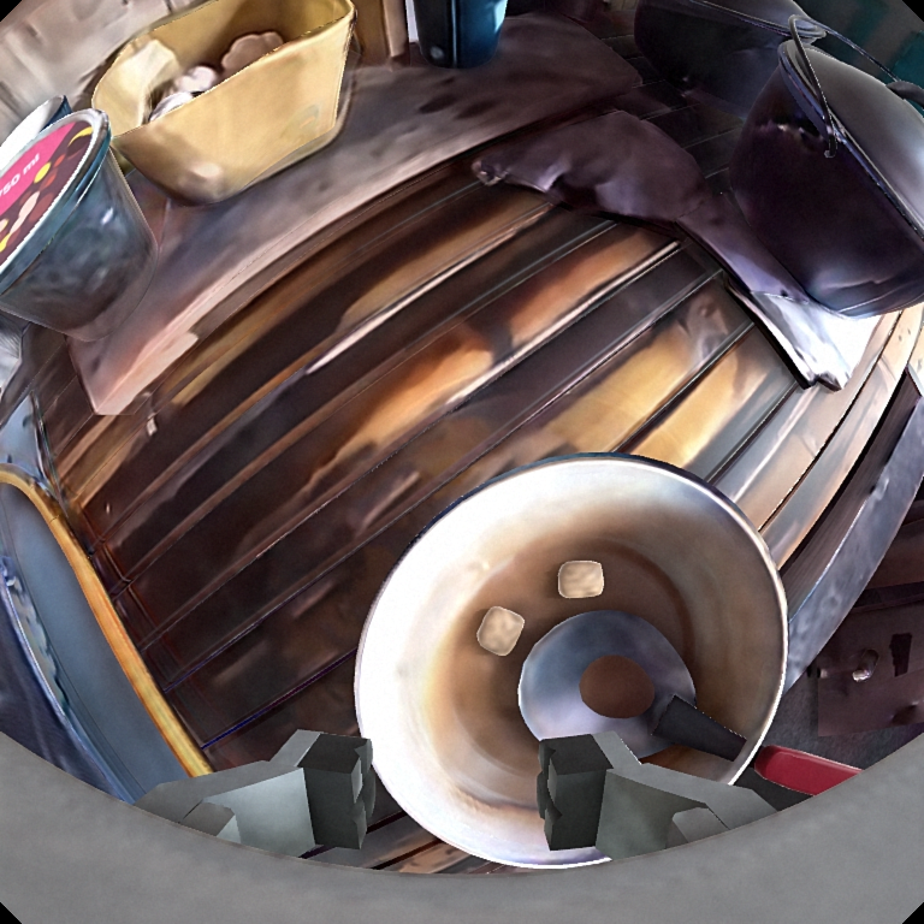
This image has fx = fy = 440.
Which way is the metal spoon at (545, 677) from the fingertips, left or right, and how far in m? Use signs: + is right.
0.039
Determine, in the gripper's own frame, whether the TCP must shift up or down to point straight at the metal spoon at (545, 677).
down
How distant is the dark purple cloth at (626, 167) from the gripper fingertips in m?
0.325
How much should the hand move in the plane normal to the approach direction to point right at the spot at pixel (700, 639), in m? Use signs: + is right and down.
[0.120, 0.010]
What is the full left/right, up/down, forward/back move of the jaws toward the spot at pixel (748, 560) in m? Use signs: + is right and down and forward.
[0.130, -0.031, 0.089]
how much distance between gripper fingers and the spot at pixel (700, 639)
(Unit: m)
0.166
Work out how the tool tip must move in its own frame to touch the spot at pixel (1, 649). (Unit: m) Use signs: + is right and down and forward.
[-0.290, 0.045, 0.081]
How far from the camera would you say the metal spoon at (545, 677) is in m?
0.184
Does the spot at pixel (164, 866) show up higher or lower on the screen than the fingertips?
lower
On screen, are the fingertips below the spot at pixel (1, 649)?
yes
